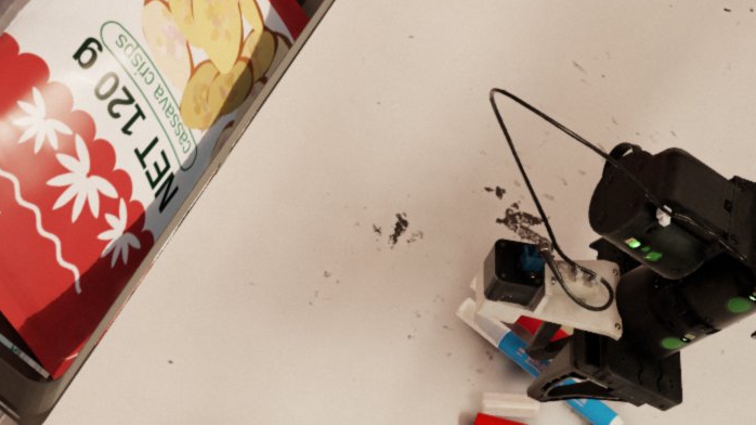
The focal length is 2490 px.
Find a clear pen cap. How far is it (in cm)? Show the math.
Pixel: (493, 399)
Endpoints: (482, 403), (539, 407)
Apparent size = √((539 − 482)² + (407 − 403)²) = 57 px
Real size ≈ 3.9 cm
Distance = focal length × real size ÷ apparent size = 2490 × 3.9 ÷ 57 = 170.4 cm
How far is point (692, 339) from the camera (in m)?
1.53
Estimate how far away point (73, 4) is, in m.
1.29
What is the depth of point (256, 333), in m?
1.69
